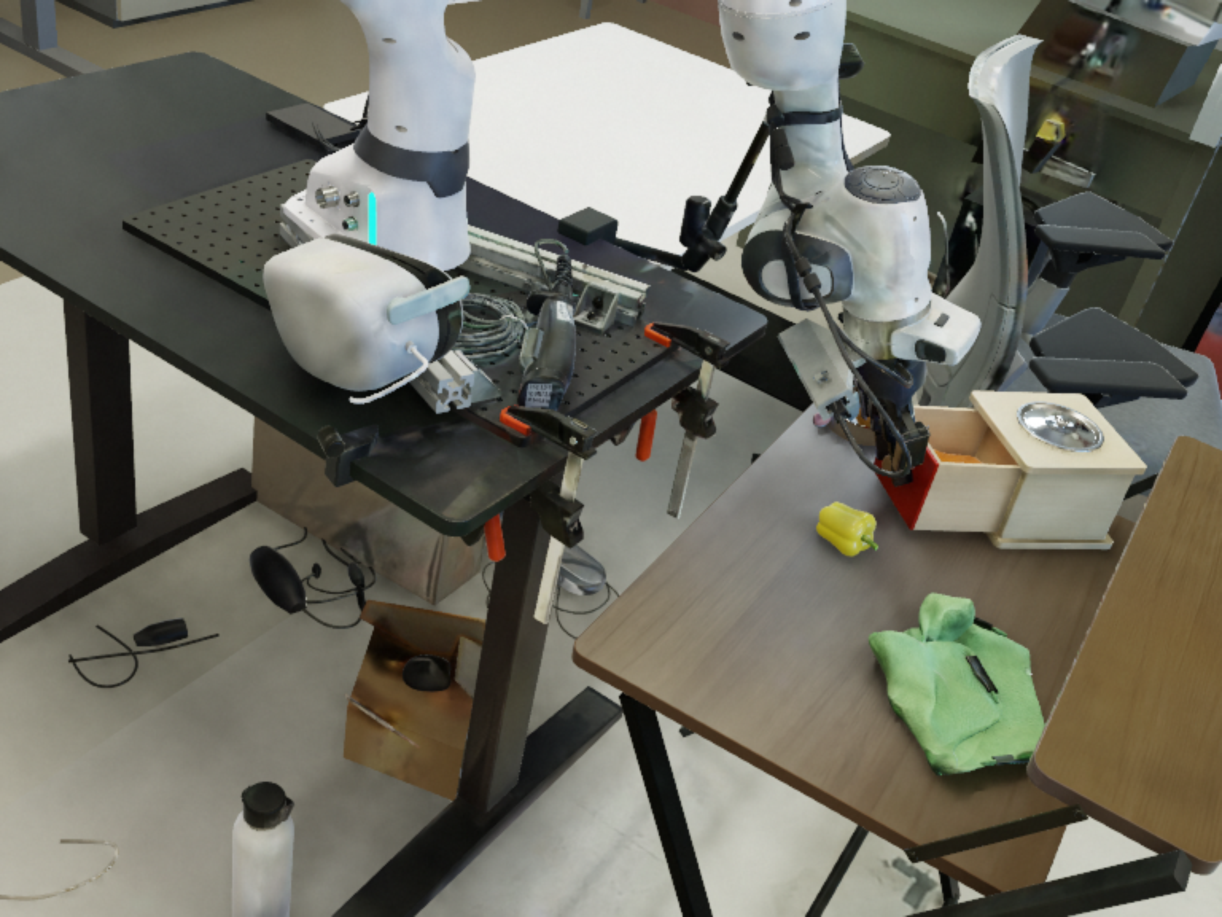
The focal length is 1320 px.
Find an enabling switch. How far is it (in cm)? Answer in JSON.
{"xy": [552, 378], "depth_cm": 132.6}
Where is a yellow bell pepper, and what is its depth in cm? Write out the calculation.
Location: (845, 532)
Endpoints: (819, 520), (873, 540)
Span in pixels = √((873 − 819)² + (540 − 520)²) = 58 px
Real span ≈ 6.0 cm
Depth = focal length × real span ÷ span in pixels = 1320 × 6.0 ÷ 58 = 136.6 cm
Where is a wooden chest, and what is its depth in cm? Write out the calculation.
Location: (1046, 483)
Endpoints: (1010, 391), (1010, 549)
Span in pixels = 549 − 391 = 158 px
Real span ≈ 18.7 cm
Depth = focal length × real span ÷ span in pixels = 1320 × 18.7 ÷ 158 = 156.2 cm
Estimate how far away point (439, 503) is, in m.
1.226
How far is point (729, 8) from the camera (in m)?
1.122
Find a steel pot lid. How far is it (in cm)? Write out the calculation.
Location: (1057, 421)
Endpoints: (1016, 412), (1103, 441)
Span in pixels = √((1103 − 1016)² + (441 − 412)²) = 92 px
Real span ≈ 9.8 cm
Depth = focal length × real span ÷ span in pixels = 1320 × 9.8 ÷ 92 = 140.6 cm
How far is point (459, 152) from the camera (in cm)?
142.3
